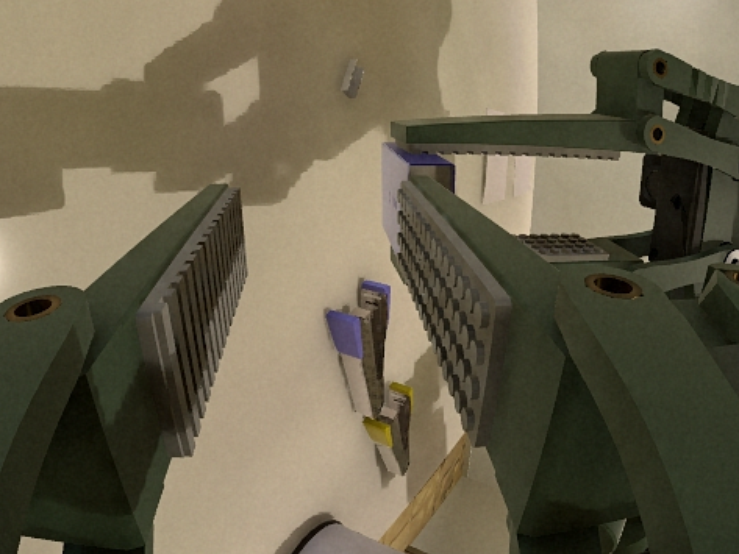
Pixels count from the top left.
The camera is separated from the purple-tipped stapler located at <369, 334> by 11.6 inches.
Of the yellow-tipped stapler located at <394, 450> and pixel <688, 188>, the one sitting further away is the yellow-tipped stapler located at <394, 450>.
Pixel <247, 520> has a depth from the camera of 10.1 inches.
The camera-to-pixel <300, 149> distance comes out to 9.4 inches.
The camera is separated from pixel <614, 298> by 1.7 inches.
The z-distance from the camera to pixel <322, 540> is 12.2 inches.
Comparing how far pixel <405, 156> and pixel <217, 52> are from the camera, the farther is pixel <217, 52>.
